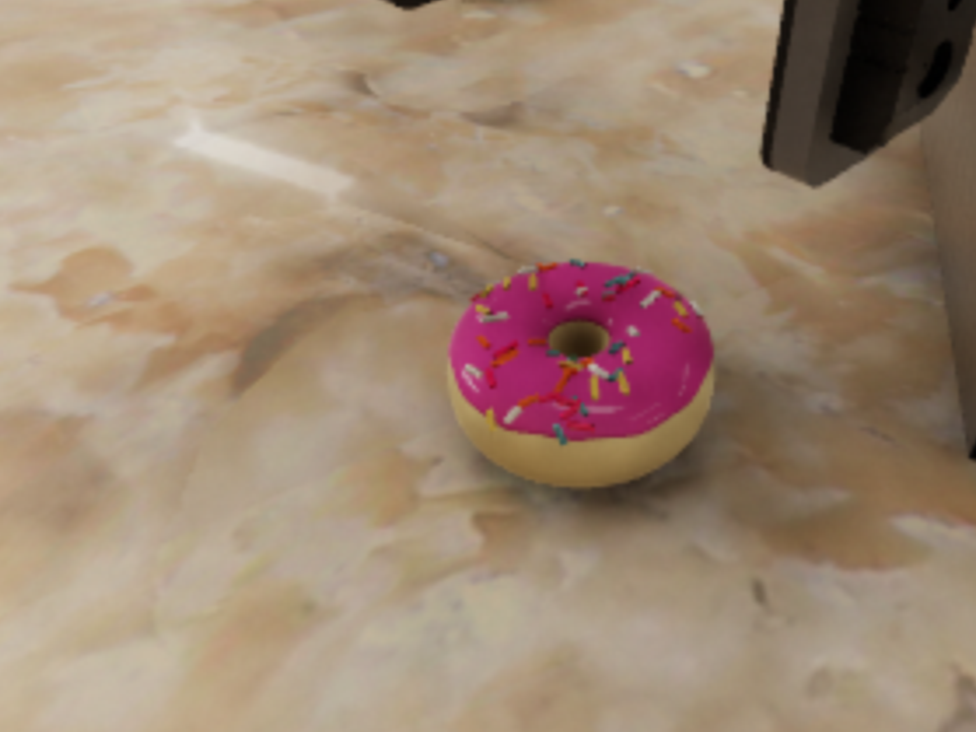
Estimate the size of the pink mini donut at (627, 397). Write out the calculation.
True size ≈ 5.2 cm
Edges: (448, 373), (713, 373)
Size in the image = 713 - 448 = 265 px
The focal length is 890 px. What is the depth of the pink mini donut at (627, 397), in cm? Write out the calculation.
Depth = focal length · true size / size in the image = 890 · 5.2 / 265 = 17.5 cm
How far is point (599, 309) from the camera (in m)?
0.184
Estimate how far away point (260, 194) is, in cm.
27.1
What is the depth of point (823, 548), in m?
0.163
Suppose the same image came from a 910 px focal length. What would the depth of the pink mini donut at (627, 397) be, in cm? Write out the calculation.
Depth = focal length · true size / size in the image = 910 · 5.2 / 265 = 17.9 cm
